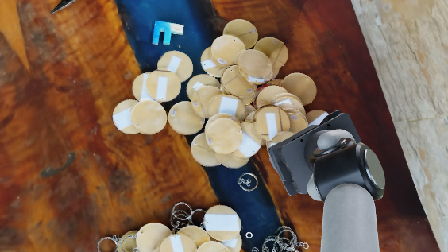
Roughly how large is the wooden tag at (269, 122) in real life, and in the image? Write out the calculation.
Actual size ≈ 5.0 cm
Edge pixels: (255, 130), (285, 113)
Apparent size = √((285 - 255)² + (130 - 113)²) = 34 px
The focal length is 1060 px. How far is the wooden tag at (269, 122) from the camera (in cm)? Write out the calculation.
Depth = focal length · actual size / apparent size = 1060 · 5.0 / 34 = 155.9 cm
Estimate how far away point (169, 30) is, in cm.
153.1
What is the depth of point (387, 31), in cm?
190.7
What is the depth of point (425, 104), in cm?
184.8
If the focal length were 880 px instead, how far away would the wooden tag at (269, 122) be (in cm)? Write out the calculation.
Depth = focal length · actual size / apparent size = 880 · 5.0 / 34 = 129.4 cm
